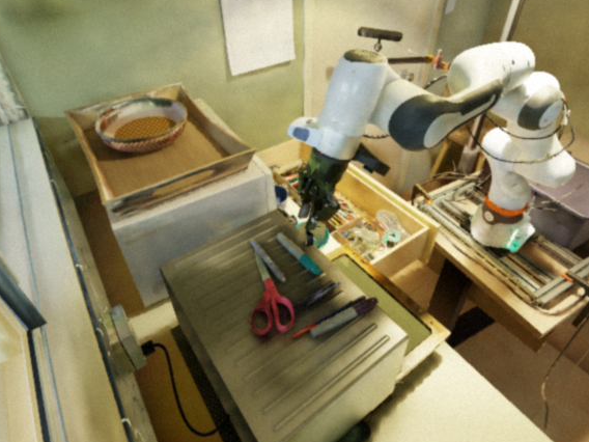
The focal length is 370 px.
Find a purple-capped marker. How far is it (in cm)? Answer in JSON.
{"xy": [335, 321], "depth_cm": 64.9}
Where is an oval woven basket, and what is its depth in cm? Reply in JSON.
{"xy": [137, 118], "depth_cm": 114.7}
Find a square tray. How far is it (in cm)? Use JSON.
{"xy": [143, 185], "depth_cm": 90.0}
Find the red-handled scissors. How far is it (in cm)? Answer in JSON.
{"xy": [268, 295], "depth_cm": 69.6}
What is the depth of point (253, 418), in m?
0.545
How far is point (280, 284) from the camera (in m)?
0.731
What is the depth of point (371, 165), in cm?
68.4
